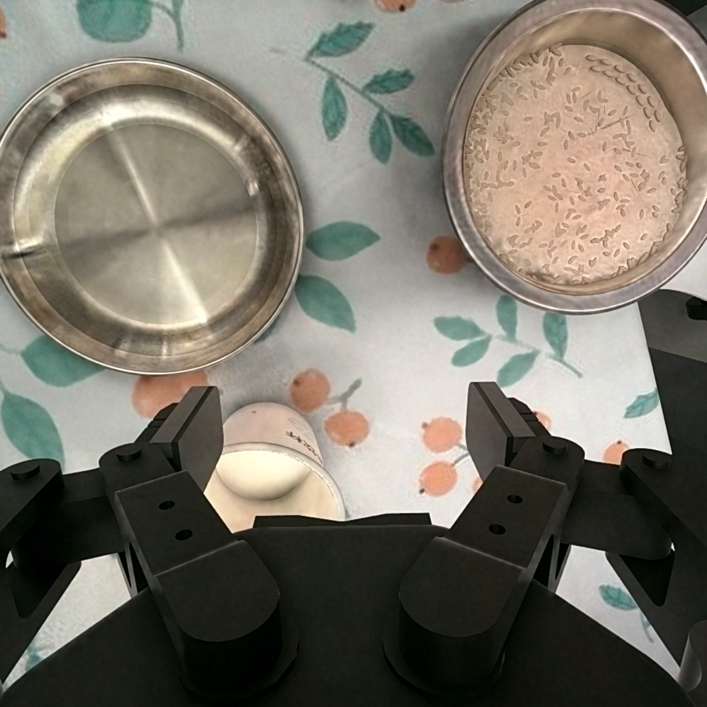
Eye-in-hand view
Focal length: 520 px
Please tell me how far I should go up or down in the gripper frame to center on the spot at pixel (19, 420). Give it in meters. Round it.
0.05 down
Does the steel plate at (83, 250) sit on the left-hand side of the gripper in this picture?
yep
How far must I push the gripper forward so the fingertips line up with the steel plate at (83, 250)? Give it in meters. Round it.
0.10
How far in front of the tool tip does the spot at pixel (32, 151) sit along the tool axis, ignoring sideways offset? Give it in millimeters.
103
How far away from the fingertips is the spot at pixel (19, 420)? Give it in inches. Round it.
8
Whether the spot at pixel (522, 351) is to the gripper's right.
yep
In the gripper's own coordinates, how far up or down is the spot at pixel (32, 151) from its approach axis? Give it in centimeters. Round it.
8 up
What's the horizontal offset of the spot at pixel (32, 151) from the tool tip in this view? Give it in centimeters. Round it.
14 left
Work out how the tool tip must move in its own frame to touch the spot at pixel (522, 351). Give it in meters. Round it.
0.10 right / 0.02 down / 0.12 forward
